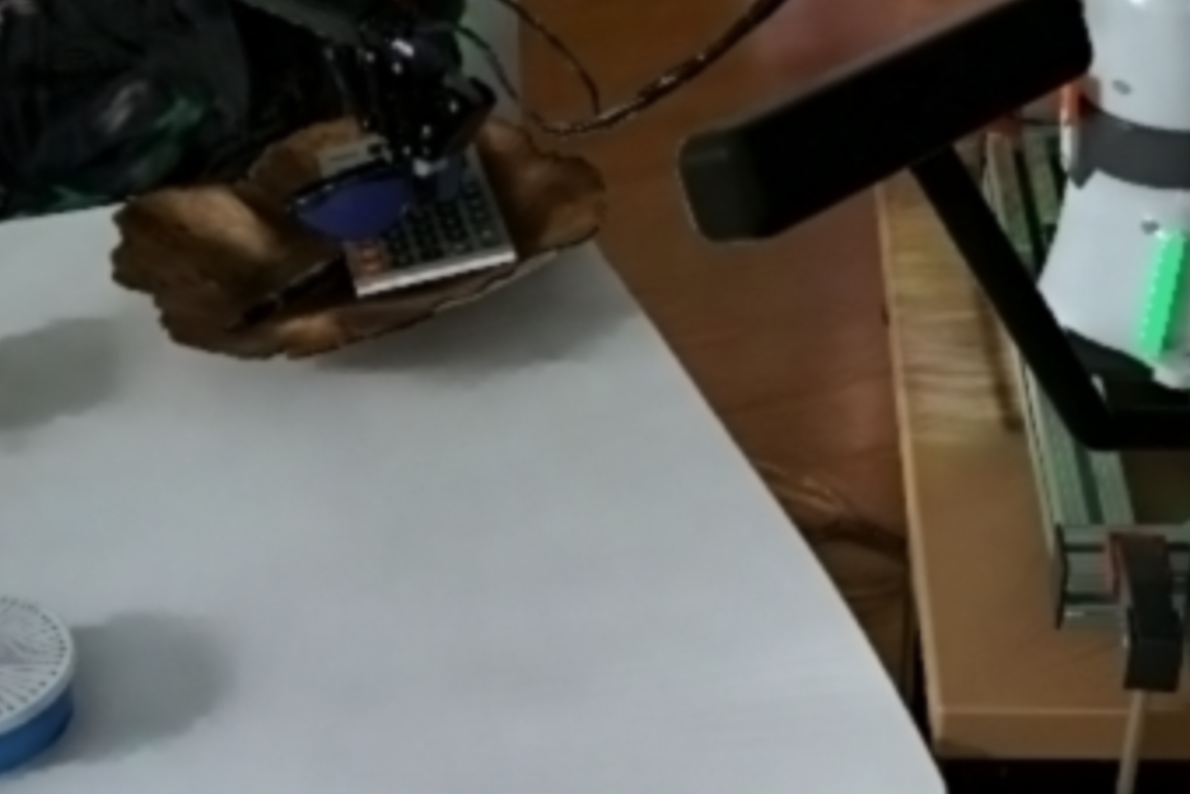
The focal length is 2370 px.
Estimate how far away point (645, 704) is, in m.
1.145
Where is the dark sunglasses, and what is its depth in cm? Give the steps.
Position in the image: (323, 208)
Endpoints: (304, 227), (405, 186)
Size in the image = √((405 - 304)² + (227 - 186)²) = 109 px
Actual size ≈ 6.5 cm
Depth = focal length × actual size / size in the image = 2370 × 6.5 / 109 = 141.3 cm
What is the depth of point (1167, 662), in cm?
108.4
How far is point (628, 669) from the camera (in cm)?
116.7
